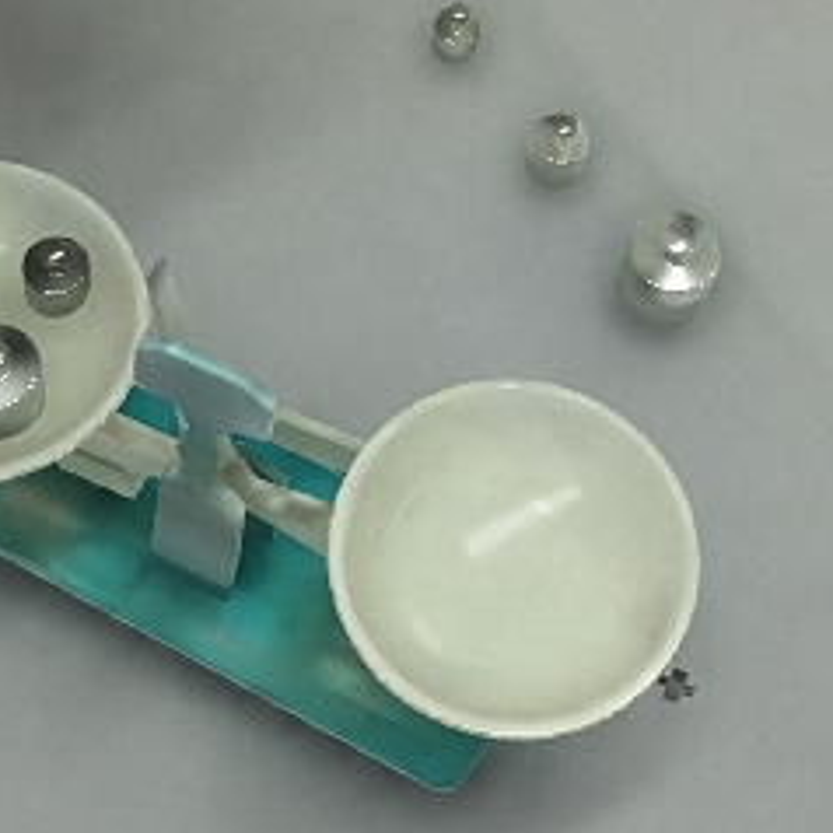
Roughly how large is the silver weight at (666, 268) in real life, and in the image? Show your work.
Real size ~ 3.0 cm
Edges: (642, 324), (691, 213)
Size in the image = sqrt((691 - 642)**2 + (324 - 213)**2) = 121 px
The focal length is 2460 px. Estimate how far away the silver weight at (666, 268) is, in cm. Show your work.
Distance = focal length * real size / size in the image = 2460 * 3.0 / 121 = 61.0 cm
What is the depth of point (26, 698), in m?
0.543
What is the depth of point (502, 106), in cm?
62.5
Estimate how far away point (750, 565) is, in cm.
58.0
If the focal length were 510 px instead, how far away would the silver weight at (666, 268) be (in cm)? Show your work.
Distance = focal length * real size / size in the image = 510 * 3.0 / 121 = 12.6 cm
